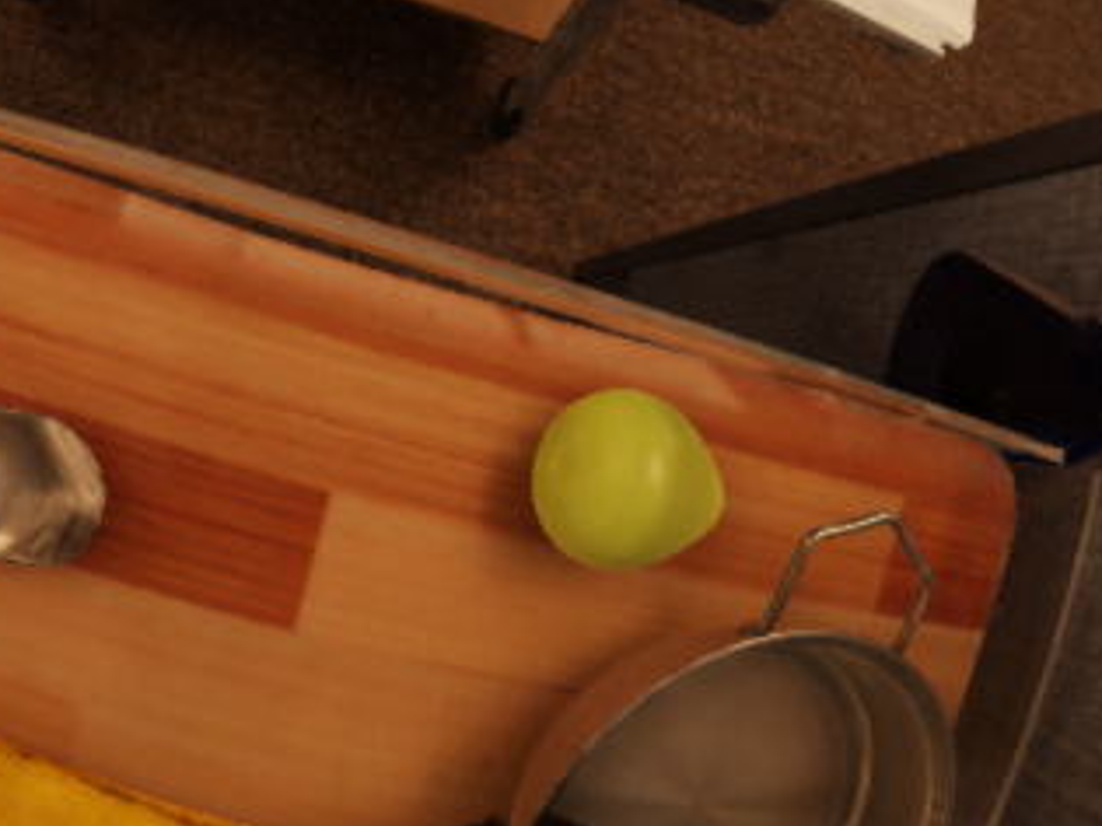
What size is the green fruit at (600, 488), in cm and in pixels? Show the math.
Actual size ≈ 3.4 cm
Endpoints: (538, 520), (702, 438)
Apparent size = √((702 - 538)² + (520 - 438)²) = 183 px
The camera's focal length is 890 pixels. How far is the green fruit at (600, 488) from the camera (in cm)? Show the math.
Depth = focal length · actual size / apparent size = 890 · 3.4 / 183 = 16.5 cm
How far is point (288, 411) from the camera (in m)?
0.172
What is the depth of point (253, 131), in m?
0.687
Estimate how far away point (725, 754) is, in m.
0.179
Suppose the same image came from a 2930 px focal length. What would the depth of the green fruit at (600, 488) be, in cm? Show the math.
Depth = focal length · actual size / apparent size = 2930 · 3.4 / 183 = 54.4 cm
